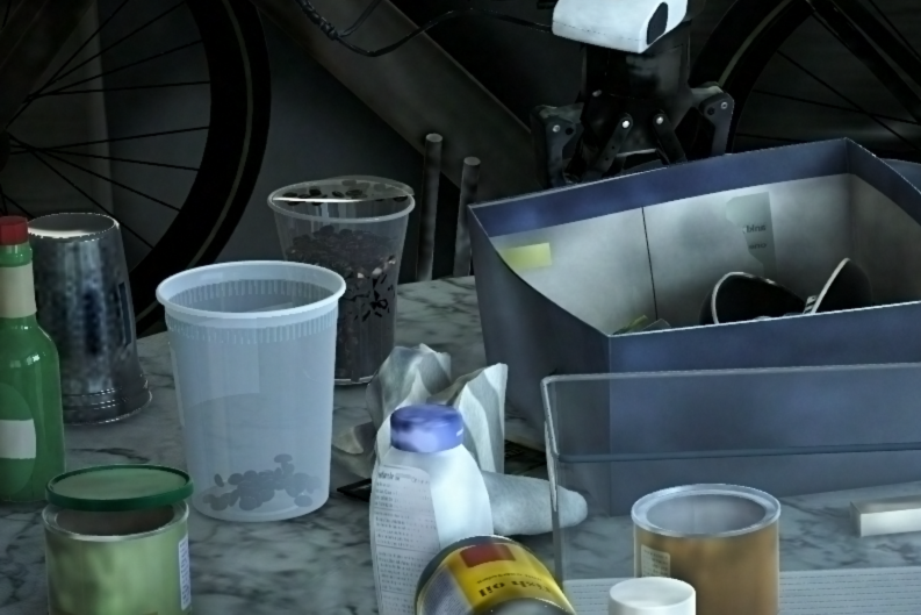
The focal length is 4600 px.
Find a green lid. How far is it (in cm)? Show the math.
Location: (163, 481)
Endpoints: (45, 487), (193, 487)
Span in pixels = 193 - 45 = 148 px
True span ≈ 8.6 cm
Depth = focal length × true span / span in pixels = 4600 × 8.6 / 148 = 267.3 cm
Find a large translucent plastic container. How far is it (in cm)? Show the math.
Location: (259, 457)
Endpoints: (250, 260), (250, 521)
Span in pixels = 521 - 260 = 261 px
True span ≈ 16.9 cm
Depth = focal length × true span / span in pixels = 4600 × 16.9 / 261 = 297.9 cm
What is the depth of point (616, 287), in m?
3.08
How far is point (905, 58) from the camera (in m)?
4.99
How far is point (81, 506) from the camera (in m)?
2.63
